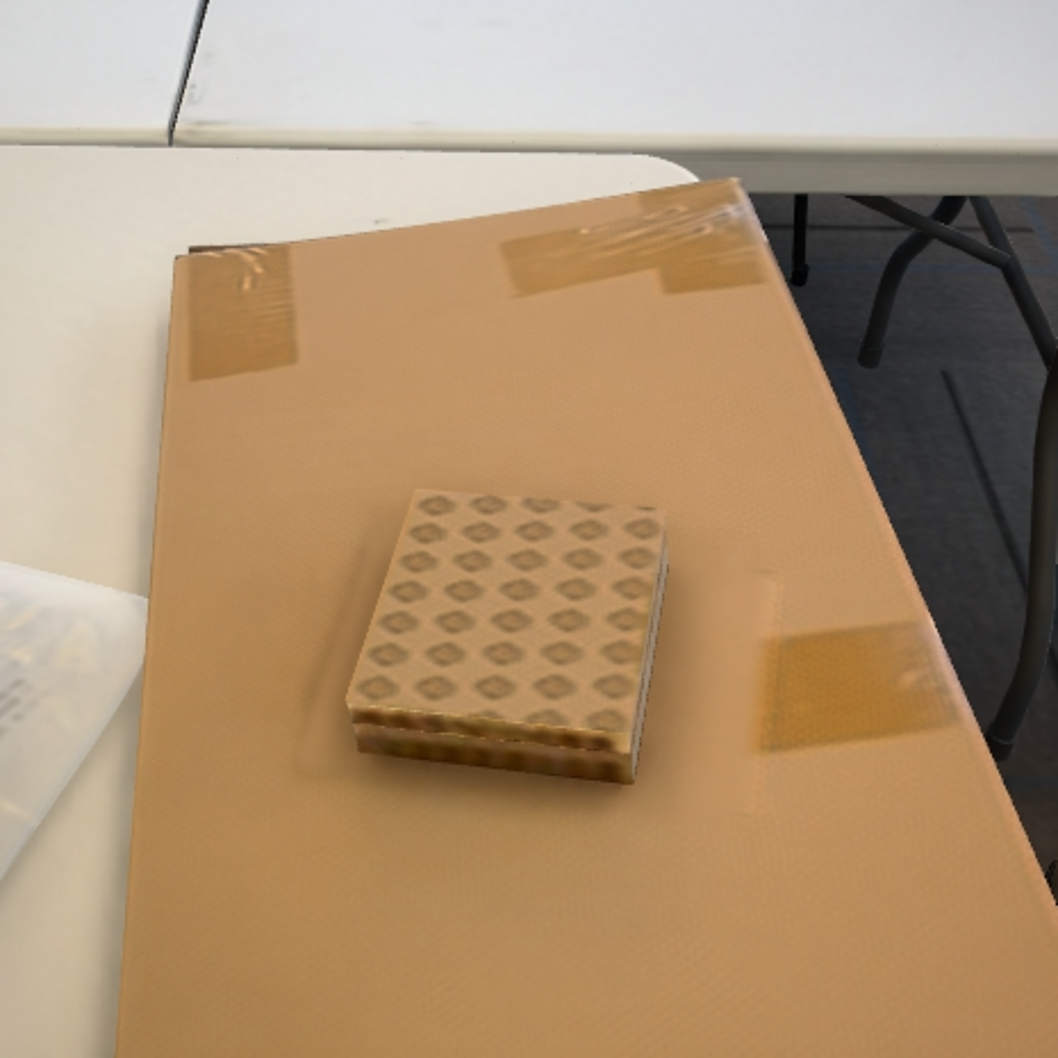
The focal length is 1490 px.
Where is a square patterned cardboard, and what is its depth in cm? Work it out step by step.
Pixel: (579, 599)
Edges: (378, 601), (650, 632)
Size in pixels = √((650 - 378)² + (632 - 601)²) = 274 px
True size ≈ 10.0 cm
Depth = focal length · true size / size in pixels = 1490 · 10.0 / 274 = 54.4 cm
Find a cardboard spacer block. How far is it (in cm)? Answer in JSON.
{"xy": [424, 749], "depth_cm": 52.9}
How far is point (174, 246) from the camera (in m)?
0.853
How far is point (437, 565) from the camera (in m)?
0.555
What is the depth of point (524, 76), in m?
1.006
